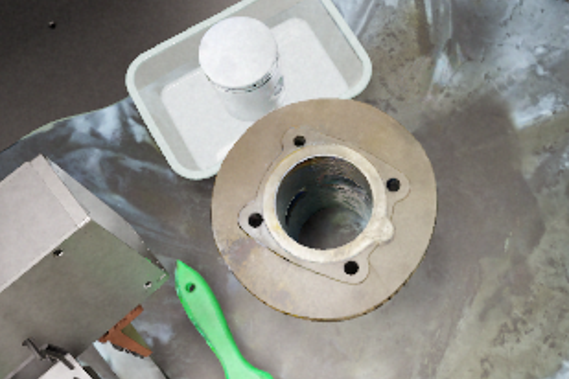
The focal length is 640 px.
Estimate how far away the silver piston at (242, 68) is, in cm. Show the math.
Real size ≈ 5.3 cm
Endpoints: (210, 84), (278, 51)
Size in pixels = √((278 - 210)² + (84 - 51)²) = 76 px
Distance from the camera = focal length · real size / size in pixels = 640 · 5.3 / 76 = 44.6 cm
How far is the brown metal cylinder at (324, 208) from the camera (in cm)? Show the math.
Real size ≈ 13.2 cm
Endpoints: (245, 288), (405, 128)
Size in pixels = √((405 - 245)² + (288 - 128)²) = 226 px
Distance from the camera = focal length · real size / size in pixels = 640 · 13.2 / 226 = 37.4 cm
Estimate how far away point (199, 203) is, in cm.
49.3
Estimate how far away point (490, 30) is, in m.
0.52
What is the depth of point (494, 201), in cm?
48.4
